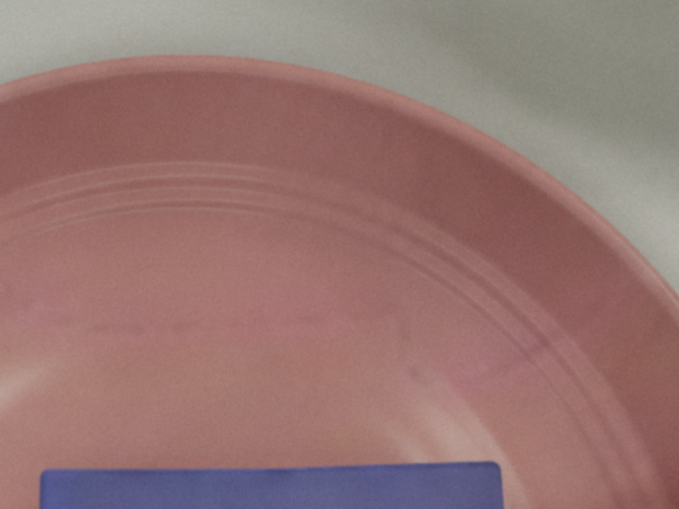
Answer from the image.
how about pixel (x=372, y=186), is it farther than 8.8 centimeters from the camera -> Yes
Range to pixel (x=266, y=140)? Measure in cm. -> 22
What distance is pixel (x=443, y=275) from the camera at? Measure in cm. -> 22
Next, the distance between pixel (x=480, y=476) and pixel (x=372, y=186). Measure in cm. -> 8
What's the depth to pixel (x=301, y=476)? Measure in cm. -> 15
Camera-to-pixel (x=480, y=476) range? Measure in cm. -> 16
